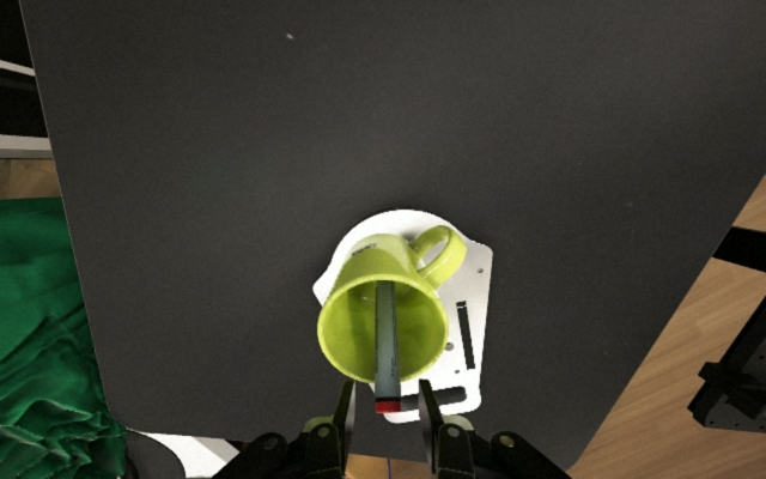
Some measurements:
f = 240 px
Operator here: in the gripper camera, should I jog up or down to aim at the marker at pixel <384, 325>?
Up.
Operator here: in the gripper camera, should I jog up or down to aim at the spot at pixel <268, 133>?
Up.
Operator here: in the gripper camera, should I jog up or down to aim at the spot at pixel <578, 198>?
Up.
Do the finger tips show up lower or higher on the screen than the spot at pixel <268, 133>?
Lower.
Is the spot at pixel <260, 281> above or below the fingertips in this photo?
Above.
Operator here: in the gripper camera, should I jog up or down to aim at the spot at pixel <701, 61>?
Up.
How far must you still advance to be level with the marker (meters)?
0.031 m.
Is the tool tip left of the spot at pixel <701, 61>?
Yes.
